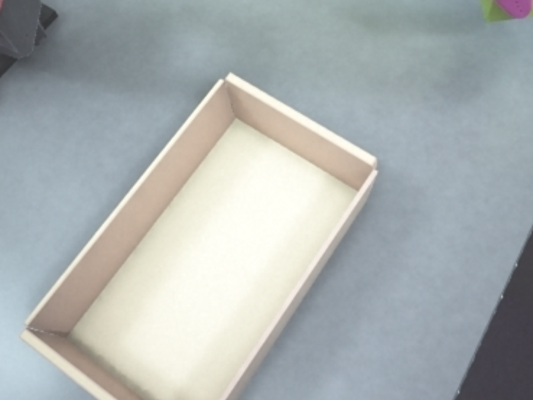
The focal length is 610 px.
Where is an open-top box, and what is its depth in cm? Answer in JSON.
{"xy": [213, 212], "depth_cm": 35.4}
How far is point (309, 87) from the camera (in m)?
0.389
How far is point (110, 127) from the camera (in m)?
0.381
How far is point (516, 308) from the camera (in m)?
1.056
